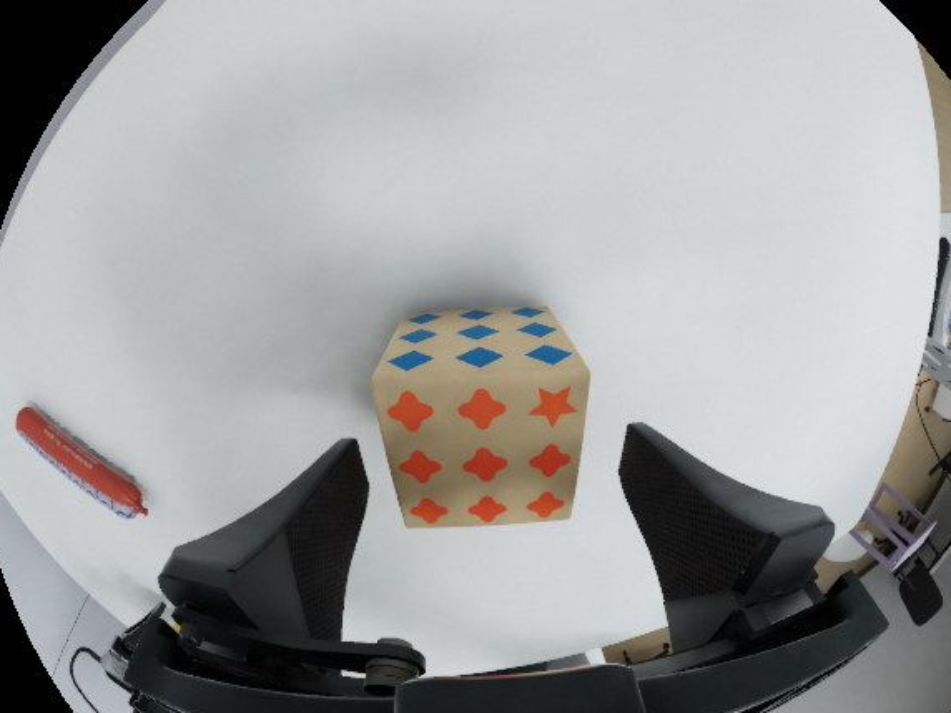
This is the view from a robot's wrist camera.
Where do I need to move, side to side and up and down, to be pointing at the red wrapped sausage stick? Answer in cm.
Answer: 26.6 cm left, 4.7 cm down
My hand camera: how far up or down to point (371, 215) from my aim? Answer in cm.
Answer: 7.5 cm up
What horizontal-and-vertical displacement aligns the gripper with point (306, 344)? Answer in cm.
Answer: 7.6 cm left, 2.7 cm up
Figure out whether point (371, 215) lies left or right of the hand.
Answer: Left
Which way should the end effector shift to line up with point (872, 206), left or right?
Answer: Right
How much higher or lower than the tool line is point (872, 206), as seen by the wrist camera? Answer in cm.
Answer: 11.1 cm up
